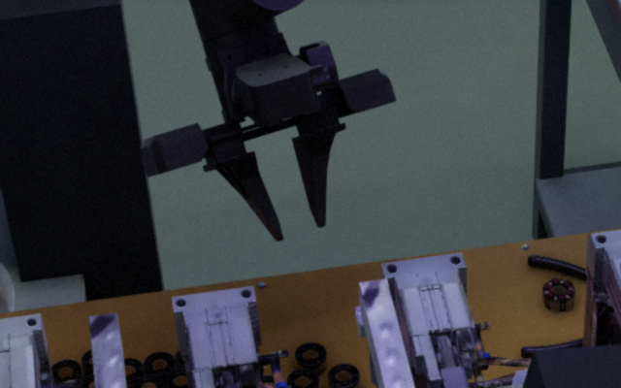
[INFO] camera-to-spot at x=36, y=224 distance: 1.91 m.
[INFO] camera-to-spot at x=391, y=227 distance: 3.01 m.
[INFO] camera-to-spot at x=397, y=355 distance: 1.07 m.
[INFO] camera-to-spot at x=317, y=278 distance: 1.64 m.
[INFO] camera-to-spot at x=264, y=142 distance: 3.18 m.
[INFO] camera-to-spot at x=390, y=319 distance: 1.09 m.
